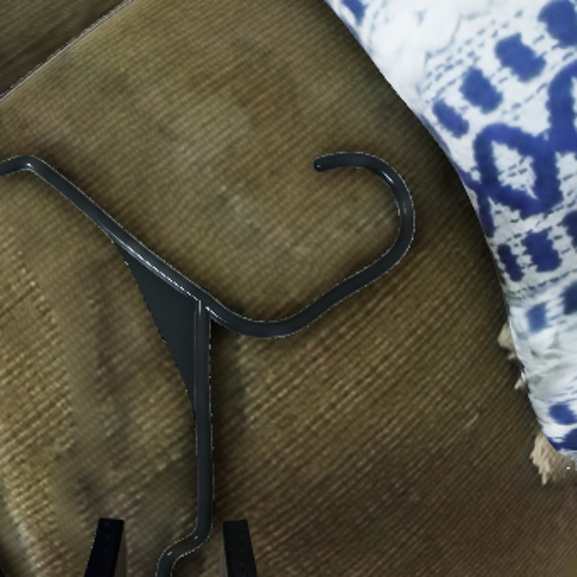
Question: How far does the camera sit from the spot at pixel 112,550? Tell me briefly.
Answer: 11cm, roughly.

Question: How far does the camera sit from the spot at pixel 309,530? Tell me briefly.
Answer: 19cm, roughly.

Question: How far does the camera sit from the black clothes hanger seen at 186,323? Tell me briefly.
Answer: 18cm, roughly.

